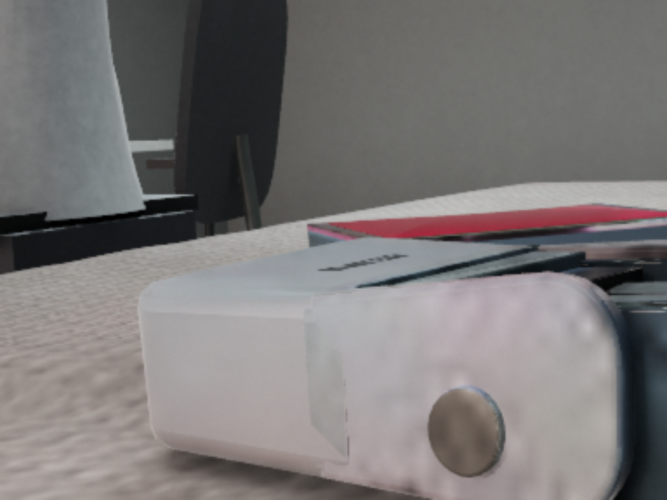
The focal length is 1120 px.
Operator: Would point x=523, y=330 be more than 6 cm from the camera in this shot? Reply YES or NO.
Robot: YES
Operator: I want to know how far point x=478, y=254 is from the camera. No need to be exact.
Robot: 18 cm
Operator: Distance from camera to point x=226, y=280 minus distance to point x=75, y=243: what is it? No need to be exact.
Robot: -44 cm
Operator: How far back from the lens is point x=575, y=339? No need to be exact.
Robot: 12 cm
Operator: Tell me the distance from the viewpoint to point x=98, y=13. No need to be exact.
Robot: 64 cm
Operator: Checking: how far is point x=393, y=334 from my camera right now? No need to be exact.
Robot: 14 cm
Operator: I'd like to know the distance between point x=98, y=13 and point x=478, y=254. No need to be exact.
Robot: 50 cm
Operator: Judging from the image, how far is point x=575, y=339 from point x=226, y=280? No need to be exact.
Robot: 6 cm
